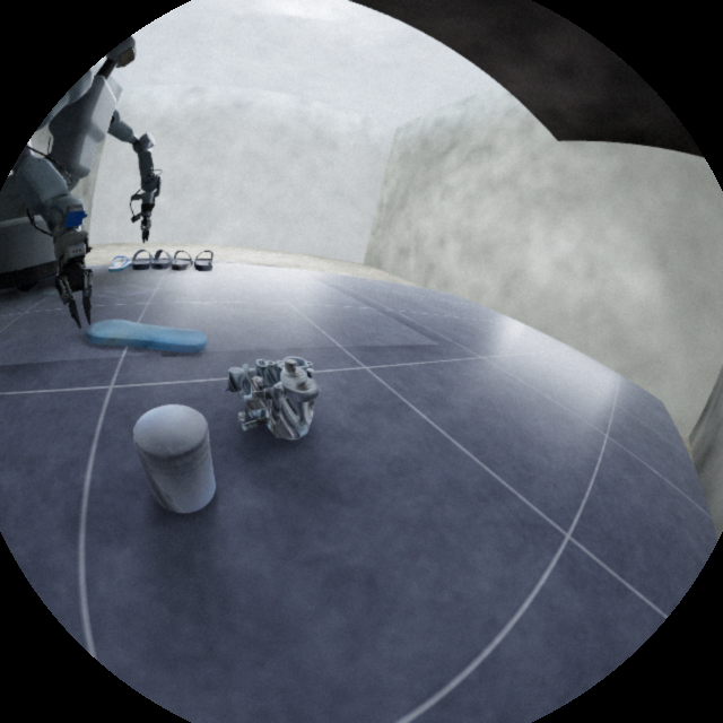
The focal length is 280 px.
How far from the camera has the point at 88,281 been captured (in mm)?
346

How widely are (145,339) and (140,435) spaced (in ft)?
1.03

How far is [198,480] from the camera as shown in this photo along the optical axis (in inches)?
6.29

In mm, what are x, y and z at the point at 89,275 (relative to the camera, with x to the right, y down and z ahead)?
(-551, -175, 343)

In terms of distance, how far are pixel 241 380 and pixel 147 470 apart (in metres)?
0.15

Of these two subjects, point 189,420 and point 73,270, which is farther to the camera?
point 73,270

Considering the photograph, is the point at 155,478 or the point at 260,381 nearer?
the point at 155,478

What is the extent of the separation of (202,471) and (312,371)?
0.489 feet

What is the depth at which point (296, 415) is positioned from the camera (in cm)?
25.1

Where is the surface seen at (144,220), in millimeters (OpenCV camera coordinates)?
(-997, -645, 866)

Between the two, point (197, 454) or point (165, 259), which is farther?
point (165, 259)

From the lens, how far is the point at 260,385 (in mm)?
254

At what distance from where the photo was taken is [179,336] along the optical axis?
399 mm

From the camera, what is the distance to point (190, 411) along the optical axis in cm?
17.7

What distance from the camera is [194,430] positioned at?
0.528 ft

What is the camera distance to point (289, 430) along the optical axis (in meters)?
0.26

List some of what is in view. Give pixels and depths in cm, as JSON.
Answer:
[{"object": "grey metal piston", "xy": [188, 467], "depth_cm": 14.8}, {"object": "grey carburetor", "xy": [290, 395], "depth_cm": 24.2}]

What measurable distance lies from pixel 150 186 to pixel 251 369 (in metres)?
1.27
